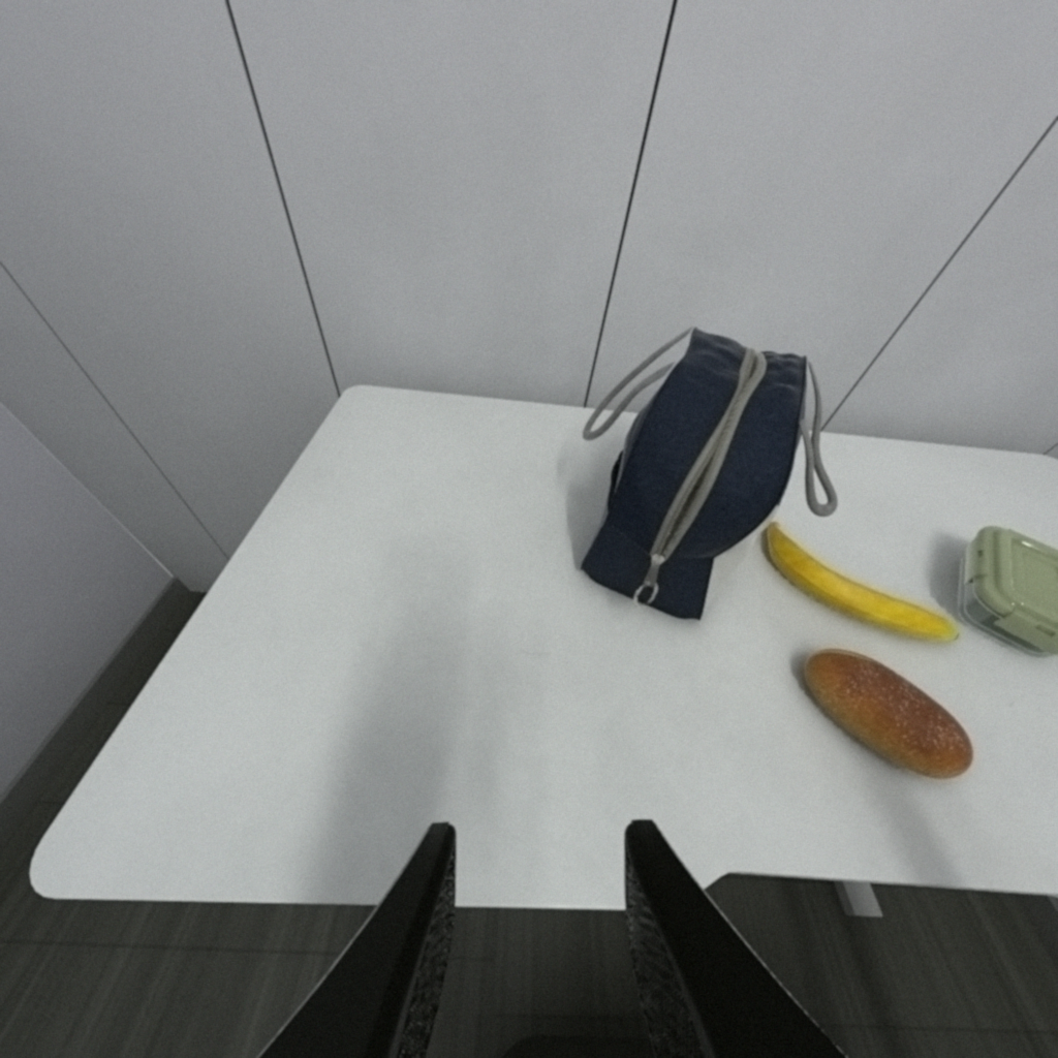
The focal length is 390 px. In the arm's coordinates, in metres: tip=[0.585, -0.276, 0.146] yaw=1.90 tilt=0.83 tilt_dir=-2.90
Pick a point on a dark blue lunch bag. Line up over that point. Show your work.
Dark blue lunch bag: pixel (721, 487)
Where the gripper would land: (499, 875)
Error right in the picture ≈ 0.143 m
Error up in the picture ≈ 0.210 m
Picture right, in the arm's axes = (cos(yaw), sin(yaw)) = (cos(1.90), sin(1.90)) = (-0.323, 0.946)
Picture up, in the arm's axes = (-sin(yaw), cos(yaw)) = (-0.946, -0.323)
Move = error right × picture right + error up × picture up = 0.143 × (-0.323, 0.946) + 0.210 × (-0.946, -0.323) = (-0.245, 0.067) m
New position = tip + move = (0.585, -0.276) + (-0.245, 0.067) = (0.340, -0.209) m
Length of the move = √((-0.245)² + 0.067²) = 0.254 m
Already lined up (within 0.02 m)? 0.254 ≥ 0.02, so no
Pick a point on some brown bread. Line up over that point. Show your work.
Brown bread: pixel (865, 707)
Where the gripper would land: (499, 875)
Error right in the picture ≈ 0.288 m
Error up in the picture ≈ 0.103 m
Picture right, in the arm's axes = (cos(yaw), sin(yaw)) = (cos(1.90), sin(1.90)) = (-0.323, 0.946)
Picture up, in the arm's axes = (-sin(yaw), cos(yaw)) = (-0.946, -0.323)
Move = error right × picture right + error up × picture up = 0.288 × (-0.323, 0.946) + 0.103 × (-0.946, -0.323) = (-0.190, 0.239) m
New position = tip + move = (0.585, -0.276) + (-0.190, 0.239) = (0.395, -0.037) m
Length of the move = √((-0.190)² + 0.239²) = 0.305 m
Already lined up (within 0.02 m)? 0.305 ≥ 0.02, so no
